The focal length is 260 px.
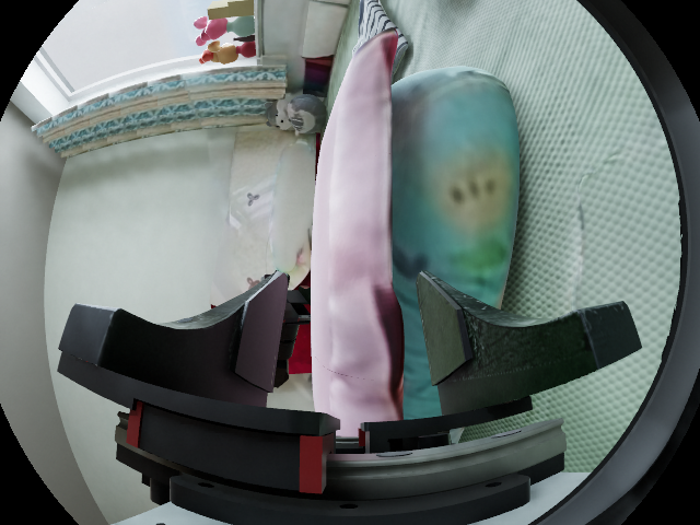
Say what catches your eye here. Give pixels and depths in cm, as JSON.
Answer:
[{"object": "pink pillow", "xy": [364, 294], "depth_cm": 15.7}, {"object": "grey plush toy", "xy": [310, 111], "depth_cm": 116.4}]

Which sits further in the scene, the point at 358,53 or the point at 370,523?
the point at 358,53

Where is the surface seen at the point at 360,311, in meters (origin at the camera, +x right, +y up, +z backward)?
(0.006, -0.030, -0.158)

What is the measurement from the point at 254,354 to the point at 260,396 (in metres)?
0.027

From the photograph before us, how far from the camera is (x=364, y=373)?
158 mm

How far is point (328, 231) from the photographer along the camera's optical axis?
0.191 meters

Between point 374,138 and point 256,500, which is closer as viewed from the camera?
point 256,500

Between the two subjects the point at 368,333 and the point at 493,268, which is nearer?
the point at 368,333

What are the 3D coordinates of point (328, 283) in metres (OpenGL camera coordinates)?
(-0.015, -0.015, -0.177)

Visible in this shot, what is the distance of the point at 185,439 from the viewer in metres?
0.025

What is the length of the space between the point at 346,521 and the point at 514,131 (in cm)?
24.6

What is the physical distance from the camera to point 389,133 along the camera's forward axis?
174 millimetres

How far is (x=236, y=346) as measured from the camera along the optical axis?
8.5cm

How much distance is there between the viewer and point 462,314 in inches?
3.45

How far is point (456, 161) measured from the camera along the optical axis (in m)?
0.173

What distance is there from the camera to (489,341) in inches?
2.68

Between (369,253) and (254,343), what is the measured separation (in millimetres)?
91

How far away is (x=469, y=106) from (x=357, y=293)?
0.553 ft
